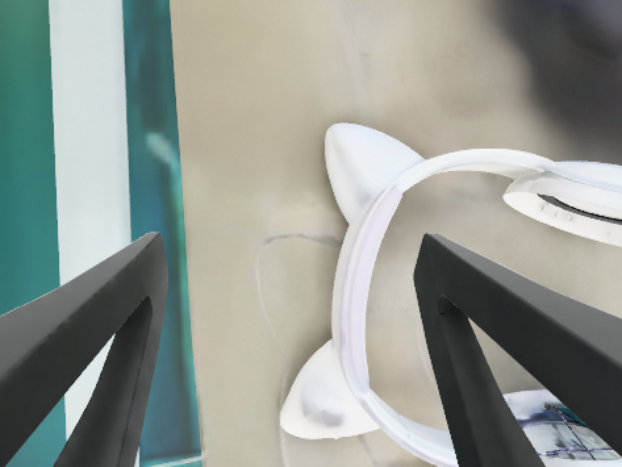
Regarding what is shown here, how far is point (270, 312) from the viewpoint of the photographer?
0.24 m

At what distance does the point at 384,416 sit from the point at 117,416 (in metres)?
0.17

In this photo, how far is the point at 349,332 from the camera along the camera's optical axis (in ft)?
0.70

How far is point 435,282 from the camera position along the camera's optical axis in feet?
0.30

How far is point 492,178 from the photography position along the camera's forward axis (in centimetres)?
27.0

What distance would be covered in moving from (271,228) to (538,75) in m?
0.20

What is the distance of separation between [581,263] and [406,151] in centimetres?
15.2

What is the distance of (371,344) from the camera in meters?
0.25

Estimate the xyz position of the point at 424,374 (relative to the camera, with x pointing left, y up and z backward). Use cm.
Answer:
(-6.7, -8.5, -26.3)

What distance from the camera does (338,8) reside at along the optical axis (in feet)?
0.78

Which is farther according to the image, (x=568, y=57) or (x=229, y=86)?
(x=568, y=57)

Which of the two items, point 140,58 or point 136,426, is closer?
point 136,426

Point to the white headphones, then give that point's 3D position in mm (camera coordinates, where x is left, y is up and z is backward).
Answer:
(317,388), at (-3, -80, -220)

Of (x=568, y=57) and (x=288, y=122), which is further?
(x=568, y=57)

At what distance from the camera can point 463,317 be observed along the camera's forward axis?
90mm

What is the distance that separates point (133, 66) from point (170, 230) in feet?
0.30

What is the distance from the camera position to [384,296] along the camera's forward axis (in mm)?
254

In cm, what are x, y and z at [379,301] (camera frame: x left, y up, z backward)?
(-4.0, -4.0, -25.3)
